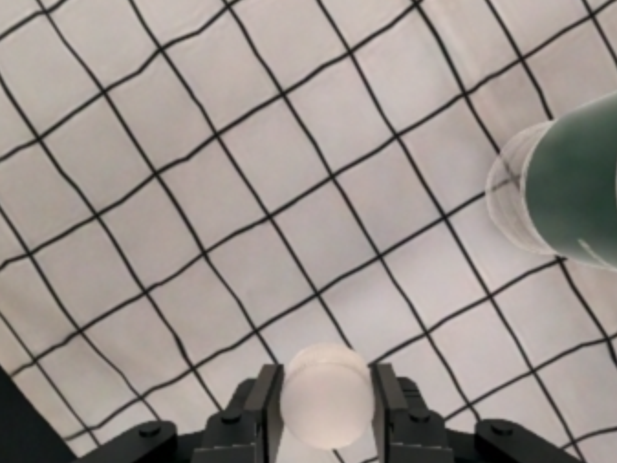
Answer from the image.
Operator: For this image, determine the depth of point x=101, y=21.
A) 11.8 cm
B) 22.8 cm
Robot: B
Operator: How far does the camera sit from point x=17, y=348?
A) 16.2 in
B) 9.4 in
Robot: B
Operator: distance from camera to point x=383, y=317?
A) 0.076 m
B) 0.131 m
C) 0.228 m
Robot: C
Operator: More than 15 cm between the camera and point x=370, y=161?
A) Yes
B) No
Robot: A
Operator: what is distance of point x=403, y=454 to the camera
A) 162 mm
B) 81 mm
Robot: B
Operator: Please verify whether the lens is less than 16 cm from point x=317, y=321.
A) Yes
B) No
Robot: B
